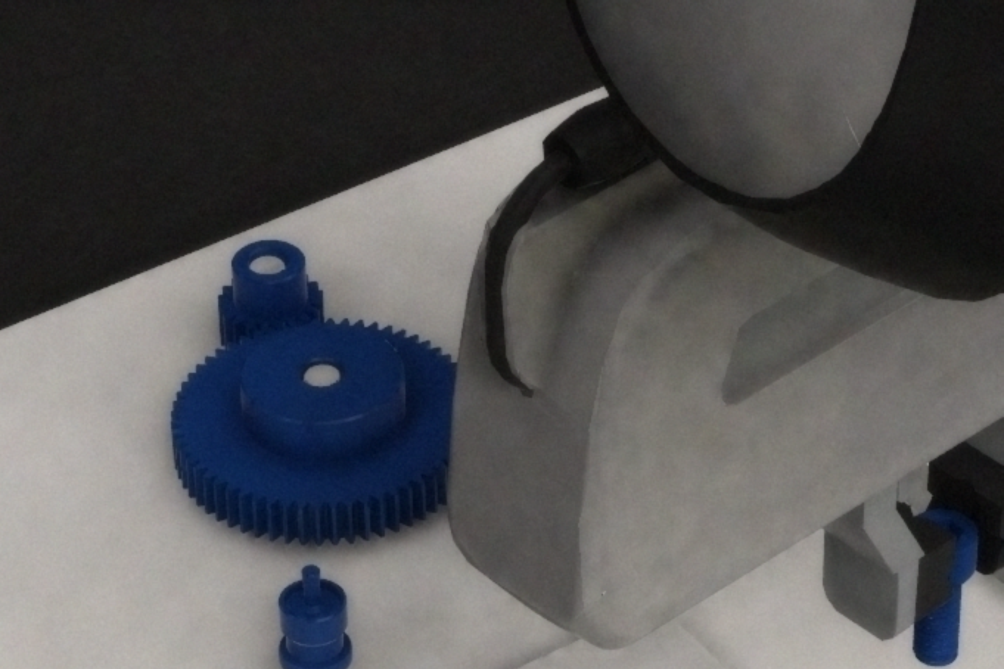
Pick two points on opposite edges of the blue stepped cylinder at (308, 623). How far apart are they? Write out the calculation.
Real span ≈ 1.3 cm
Edge pixels: (280, 623), (347, 623)
Span in pixels = 347 - 280 = 67 px
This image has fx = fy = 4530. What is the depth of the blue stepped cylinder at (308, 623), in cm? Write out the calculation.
Distance from the camera = focal length · real span / span in pixels = 4530 · 1.3 / 67 = 87.9 cm
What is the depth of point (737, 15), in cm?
54.1
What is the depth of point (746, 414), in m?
0.71
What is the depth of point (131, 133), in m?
1.04
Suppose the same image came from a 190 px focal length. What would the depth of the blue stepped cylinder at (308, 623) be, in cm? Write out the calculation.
Distance from the camera = focal length · real span / span in pixels = 190 · 1.3 / 67 = 3.7 cm
